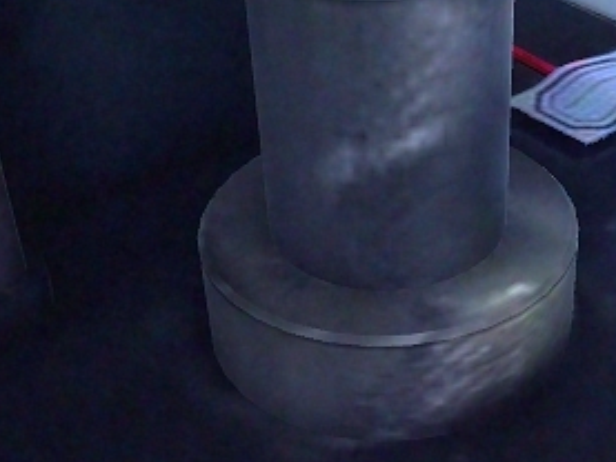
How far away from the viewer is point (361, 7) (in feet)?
0.518

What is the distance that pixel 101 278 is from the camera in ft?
0.728

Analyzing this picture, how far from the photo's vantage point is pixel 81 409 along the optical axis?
196 mm

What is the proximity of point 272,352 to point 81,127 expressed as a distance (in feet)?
0.236

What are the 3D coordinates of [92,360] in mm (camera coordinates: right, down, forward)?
(-34, 20, 205)

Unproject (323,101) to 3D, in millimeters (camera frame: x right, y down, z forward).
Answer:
(2, -17, 168)

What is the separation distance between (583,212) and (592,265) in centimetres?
1.6

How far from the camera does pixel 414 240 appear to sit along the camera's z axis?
0.586 feet

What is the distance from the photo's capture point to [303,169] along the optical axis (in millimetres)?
176

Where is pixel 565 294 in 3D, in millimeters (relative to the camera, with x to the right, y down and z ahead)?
(38, 9, 189)

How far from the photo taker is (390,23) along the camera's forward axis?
0.159 m

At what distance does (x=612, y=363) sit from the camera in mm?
196

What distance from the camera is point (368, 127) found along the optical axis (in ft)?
0.550

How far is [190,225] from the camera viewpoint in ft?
0.765
